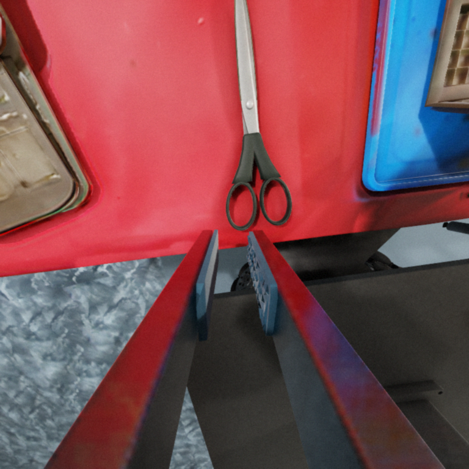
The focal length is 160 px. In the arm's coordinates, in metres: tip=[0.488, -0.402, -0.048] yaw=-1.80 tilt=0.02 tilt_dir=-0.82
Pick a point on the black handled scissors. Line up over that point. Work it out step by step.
Black handled scissors: at (245, 173)
Spot straight below the gripper: (231, 228)
Error right in the image ≈ 0.010 m
Error up in the image ≈ 0.042 m
Image right, in the arm's axes = (cos(yaw), sin(yaw)) = (cos(-1.80), sin(-1.80)) = (-0.227, -0.974)
Image up, in the arm's axes = (-sin(yaw), cos(yaw)) = (0.974, -0.227)
Move = error right · image right + error up · image up = 0.010 · (-0.227, -0.974) + 0.042 · (0.974, -0.227) = (0.039, -0.019) m
New position = tip + move = (0.488, -0.402) + (0.039, -0.019) = (0.527, -0.421) m
Distance to move = √(0.039² + (-0.019)²) = 0.043 m
Already lined up (within 0.02 m)? 0.043 ≥ 0.02, so no
